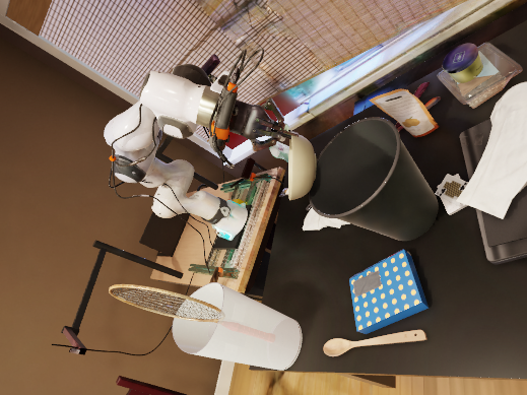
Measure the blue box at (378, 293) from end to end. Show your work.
Physical size ≈ 19.1 cm
Edge pixels: (353, 304), (418, 277)
Size in pixels = √((418 − 353)² + (304 − 277)²) = 70 px
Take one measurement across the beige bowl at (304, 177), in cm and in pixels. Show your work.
Physical size ≈ 14.1 cm
Edge pixels: (302, 136), (302, 195)
Size in pixels = 195 − 136 = 59 px
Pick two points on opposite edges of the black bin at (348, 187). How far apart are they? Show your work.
Physical size ≈ 31.4 cm
Edge pixels: (318, 156), (433, 192)
Size in pixels = √((433 − 318)² + (192 − 156)²) = 121 px
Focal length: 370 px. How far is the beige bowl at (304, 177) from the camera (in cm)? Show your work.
Depth = focal length × physical size / size in pixels = 370 × 14.1 / 59 = 88.4 cm
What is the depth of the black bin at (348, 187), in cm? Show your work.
Depth = focal length × physical size / size in pixels = 370 × 31.4 / 121 = 96.0 cm
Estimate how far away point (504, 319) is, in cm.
76.2
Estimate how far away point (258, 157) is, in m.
2.78
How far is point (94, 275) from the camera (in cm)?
168.5
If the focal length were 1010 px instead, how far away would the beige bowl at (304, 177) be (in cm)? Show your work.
Depth = focal length × physical size / size in pixels = 1010 × 14.1 / 59 = 241.4 cm
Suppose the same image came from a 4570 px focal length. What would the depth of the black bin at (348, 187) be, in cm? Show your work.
Depth = focal length × physical size / size in pixels = 4570 × 31.4 / 121 = 1185.9 cm
